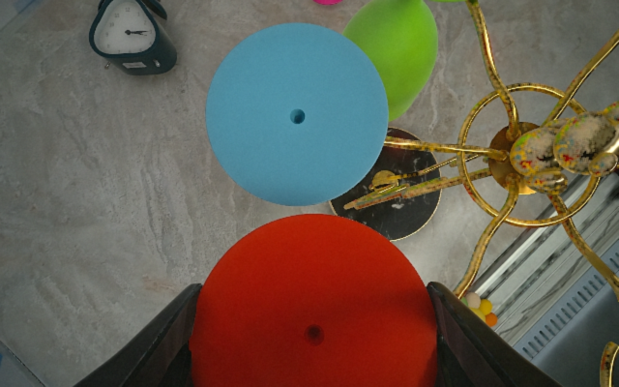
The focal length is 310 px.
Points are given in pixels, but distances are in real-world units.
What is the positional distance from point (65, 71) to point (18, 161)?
0.458 ft

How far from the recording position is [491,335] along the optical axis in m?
0.07

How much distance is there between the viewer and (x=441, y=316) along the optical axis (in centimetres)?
8.9

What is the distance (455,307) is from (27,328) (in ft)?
1.84

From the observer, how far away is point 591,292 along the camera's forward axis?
43.7 cm

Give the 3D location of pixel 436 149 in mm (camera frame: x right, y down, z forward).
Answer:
(57, -20, 140)

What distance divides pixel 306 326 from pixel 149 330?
4.4 centimetres

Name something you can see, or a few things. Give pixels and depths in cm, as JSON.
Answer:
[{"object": "gold wine glass rack", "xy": [572, 145], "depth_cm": 10.9}, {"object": "blue wine glass", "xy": [325, 95], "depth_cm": 13.0}, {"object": "dark teal alarm clock", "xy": [130, 42], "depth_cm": 39.1}]

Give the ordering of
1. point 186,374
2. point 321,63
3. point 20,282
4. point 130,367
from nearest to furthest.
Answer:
point 130,367 < point 186,374 < point 321,63 < point 20,282

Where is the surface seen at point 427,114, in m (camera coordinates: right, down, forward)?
(0.167, -0.111, 0.442)

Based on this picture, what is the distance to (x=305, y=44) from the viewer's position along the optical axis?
0.13 metres

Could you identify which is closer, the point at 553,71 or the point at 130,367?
the point at 130,367

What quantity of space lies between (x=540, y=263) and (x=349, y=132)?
452mm

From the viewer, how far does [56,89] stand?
0.43m

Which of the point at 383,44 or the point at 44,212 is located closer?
the point at 383,44

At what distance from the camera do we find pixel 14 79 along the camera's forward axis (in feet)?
1.42

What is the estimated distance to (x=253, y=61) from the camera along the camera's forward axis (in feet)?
0.42

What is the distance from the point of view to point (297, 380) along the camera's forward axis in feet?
0.31
